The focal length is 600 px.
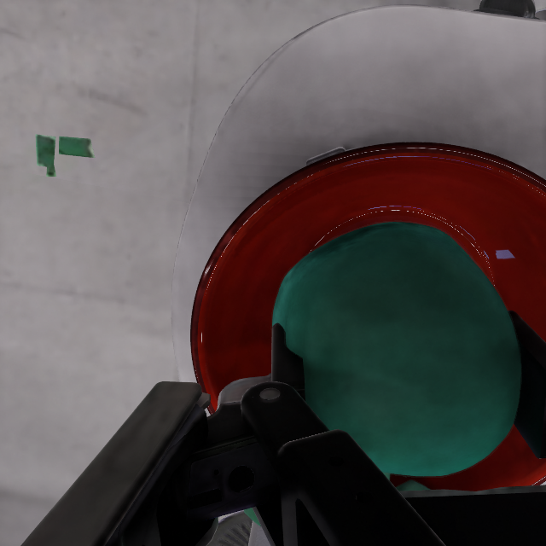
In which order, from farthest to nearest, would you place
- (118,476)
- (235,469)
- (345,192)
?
1. (345,192)
2. (235,469)
3. (118,476)

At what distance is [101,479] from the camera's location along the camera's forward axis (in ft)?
0.300

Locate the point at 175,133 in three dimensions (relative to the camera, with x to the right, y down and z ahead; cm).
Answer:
(-11.8, -16.8, 72.0)

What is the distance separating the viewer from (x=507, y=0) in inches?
11.20

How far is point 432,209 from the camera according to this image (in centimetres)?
24.8

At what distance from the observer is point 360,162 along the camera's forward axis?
0.196m

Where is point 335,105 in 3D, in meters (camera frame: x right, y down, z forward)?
(0.028, -0.075, 0.266)

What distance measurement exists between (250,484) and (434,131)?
7.71 inches

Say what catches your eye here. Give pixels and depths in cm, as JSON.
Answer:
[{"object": "green plushie", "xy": [429, 395], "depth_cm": 13.3}]

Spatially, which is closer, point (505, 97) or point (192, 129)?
point (505, 97)

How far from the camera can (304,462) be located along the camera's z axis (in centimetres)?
9.2

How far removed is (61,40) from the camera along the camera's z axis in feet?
2.281

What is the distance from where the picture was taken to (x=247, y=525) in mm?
942

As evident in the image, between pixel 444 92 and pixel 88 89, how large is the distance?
1.836 feet

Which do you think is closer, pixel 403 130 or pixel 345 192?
pixel 345 192

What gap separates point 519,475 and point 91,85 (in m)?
0.643

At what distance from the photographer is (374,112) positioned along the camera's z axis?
26.5cm

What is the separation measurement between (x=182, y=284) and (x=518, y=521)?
23.9 centimetres
